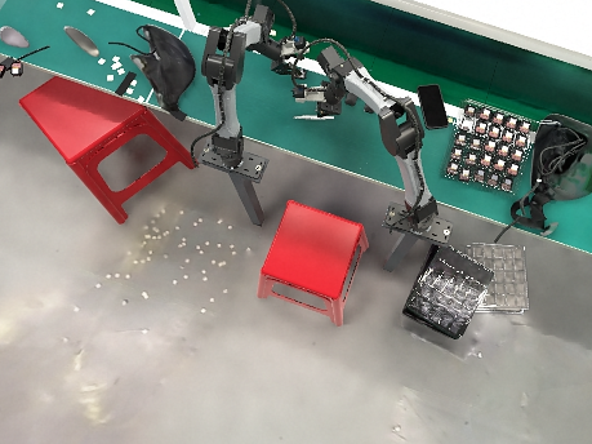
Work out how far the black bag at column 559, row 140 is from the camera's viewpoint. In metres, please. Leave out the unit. 1.63
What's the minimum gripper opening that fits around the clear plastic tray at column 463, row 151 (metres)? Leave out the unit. 0.25
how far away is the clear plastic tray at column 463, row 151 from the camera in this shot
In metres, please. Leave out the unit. 1.64
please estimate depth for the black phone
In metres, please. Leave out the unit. 1.70
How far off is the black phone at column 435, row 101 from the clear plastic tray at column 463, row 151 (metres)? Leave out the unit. 0.20
